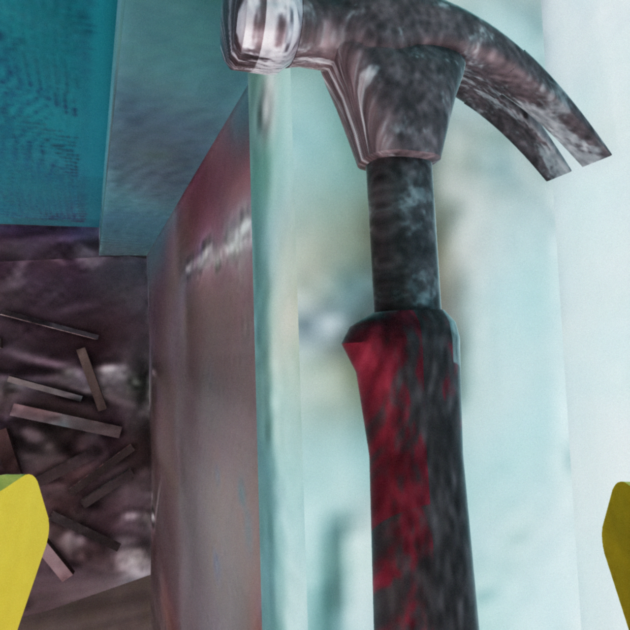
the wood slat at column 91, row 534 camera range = 820 mm.
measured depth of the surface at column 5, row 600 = 85 mm.
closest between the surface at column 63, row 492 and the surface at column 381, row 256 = The surface at column 381, row 256.
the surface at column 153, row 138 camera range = 416 mm.
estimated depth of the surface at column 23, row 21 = 331 mm.
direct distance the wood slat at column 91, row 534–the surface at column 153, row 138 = 648 mm.
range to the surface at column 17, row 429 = 802 mm.
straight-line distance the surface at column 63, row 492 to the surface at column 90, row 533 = 74 mm.
